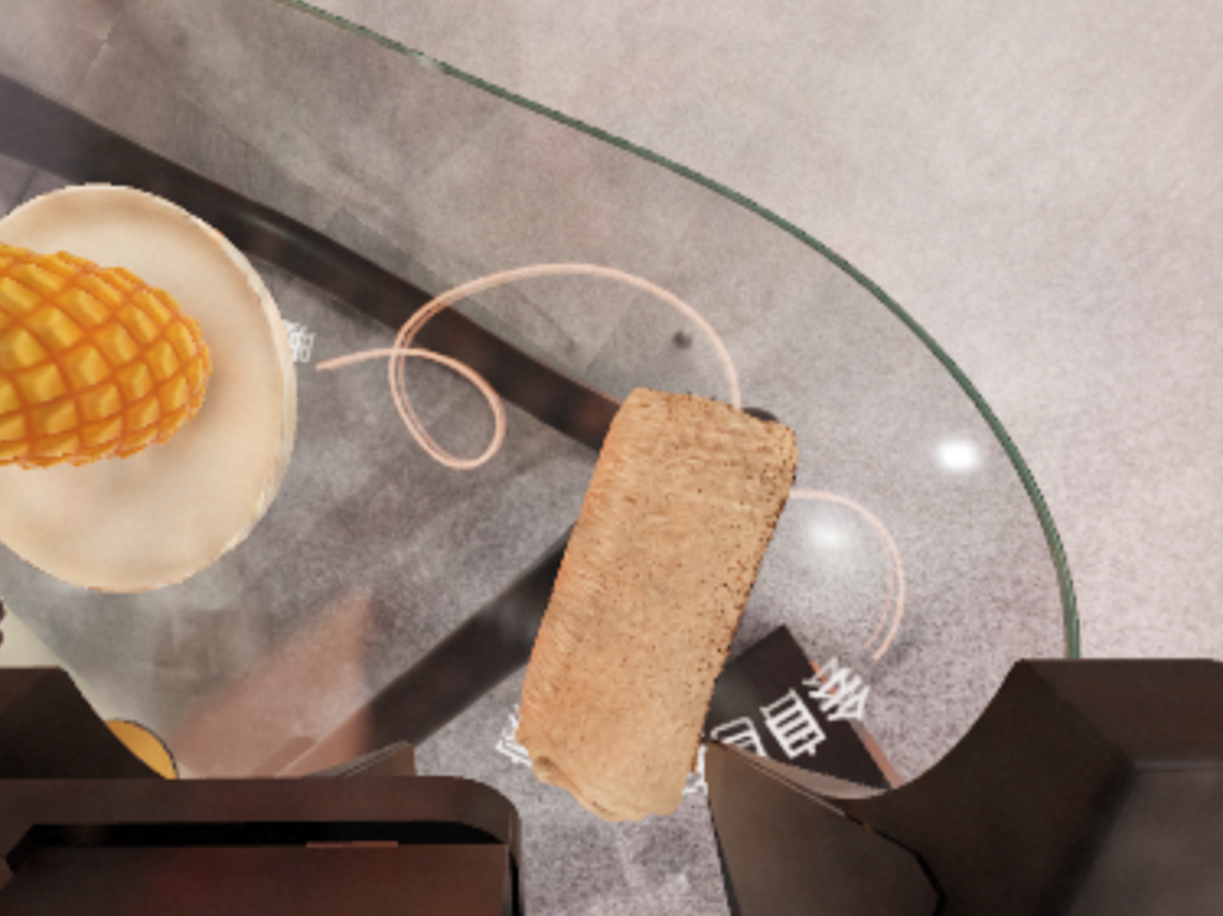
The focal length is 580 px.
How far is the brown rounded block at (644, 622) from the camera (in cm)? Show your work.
Actual size ≈ 16.8 cm
Edges: (583, 804), (719, 401)
Apparent size = √((719 − 583)² + (804 − 401)²) = 425 px
Depth = focal length × actual size / apparent size = 580 × 16.8 / 425 = 22.9 cm
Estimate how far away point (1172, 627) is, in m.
0.629
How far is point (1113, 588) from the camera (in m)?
0.632
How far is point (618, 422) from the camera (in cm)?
24.5
